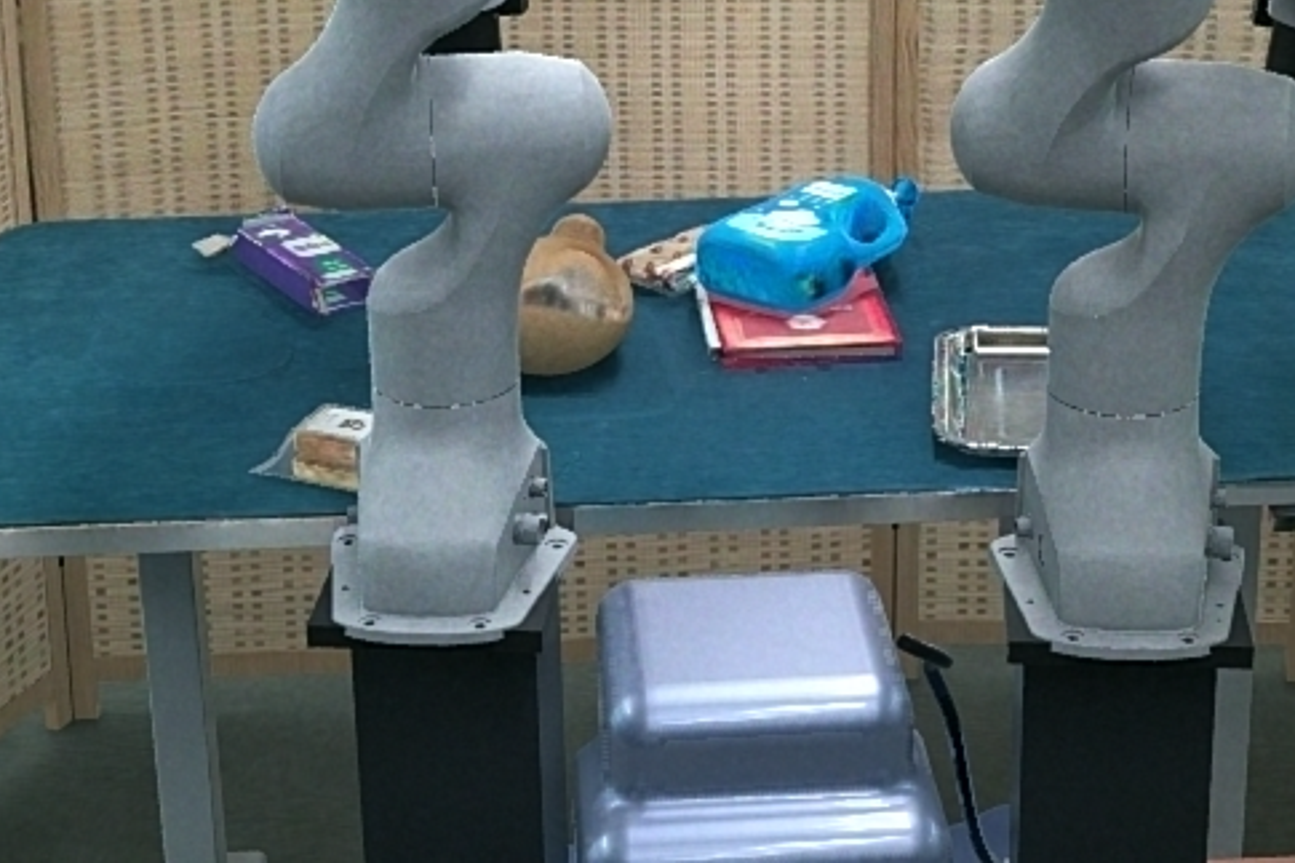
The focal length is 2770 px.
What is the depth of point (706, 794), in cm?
186.1
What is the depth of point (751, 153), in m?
3.17
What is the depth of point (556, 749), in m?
2.19
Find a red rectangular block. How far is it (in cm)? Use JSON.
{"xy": [874, 335], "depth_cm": 247.0}
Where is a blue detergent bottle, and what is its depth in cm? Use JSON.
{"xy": [783, 247], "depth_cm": 250.2}
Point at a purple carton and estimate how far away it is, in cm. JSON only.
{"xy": [279, 233], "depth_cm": 271.1}
